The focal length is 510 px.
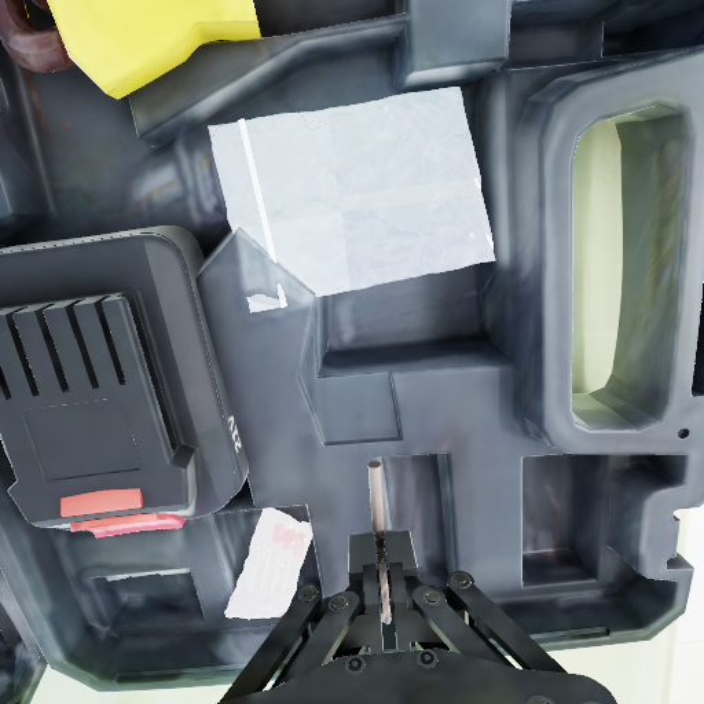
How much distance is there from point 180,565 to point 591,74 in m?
0.220

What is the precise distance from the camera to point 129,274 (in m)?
0.148

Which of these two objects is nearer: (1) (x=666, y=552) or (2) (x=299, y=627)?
(2) (x=299, y=627)

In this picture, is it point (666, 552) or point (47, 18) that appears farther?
point (666, 552)

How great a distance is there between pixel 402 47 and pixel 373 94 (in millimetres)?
17

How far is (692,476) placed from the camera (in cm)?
16.8

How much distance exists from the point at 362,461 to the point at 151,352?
0.274 feet

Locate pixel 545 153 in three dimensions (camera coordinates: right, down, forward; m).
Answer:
(0.051, -0.052, 0.133)

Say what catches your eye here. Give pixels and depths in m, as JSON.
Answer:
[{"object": "black drill battery pack", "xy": [127, 311], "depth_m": 0.141}]

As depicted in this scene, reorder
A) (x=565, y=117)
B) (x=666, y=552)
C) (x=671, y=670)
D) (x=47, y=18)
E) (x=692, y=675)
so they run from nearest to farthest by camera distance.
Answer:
(x=565, y=117) → (x=47, y=18) → (x=666, y=552) → (x=671, y=670) → (x=692, y=675)

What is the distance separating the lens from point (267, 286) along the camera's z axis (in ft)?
0.528

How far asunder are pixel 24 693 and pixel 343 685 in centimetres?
17.1

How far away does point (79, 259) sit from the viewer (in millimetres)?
146

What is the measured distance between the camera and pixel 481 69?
14.8 cm

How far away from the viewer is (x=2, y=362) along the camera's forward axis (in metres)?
0.144

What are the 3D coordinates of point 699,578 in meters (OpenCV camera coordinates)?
(0.843, 0.549, 1.229)

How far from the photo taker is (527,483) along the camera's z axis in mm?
210

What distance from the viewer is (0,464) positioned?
178mm
